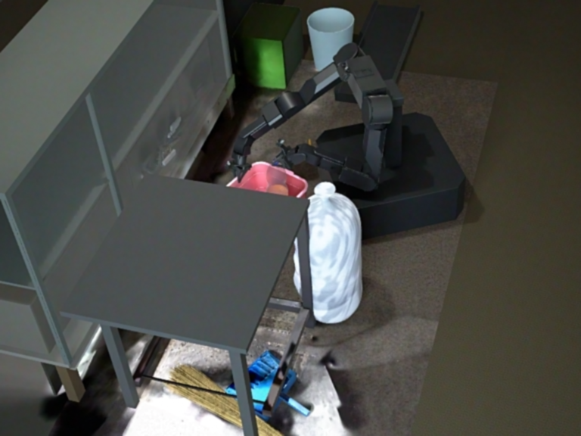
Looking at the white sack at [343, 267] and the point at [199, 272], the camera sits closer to the point at [199, 272].
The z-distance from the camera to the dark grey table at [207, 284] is 324 centimeters.
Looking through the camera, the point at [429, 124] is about 462 centimeters away.
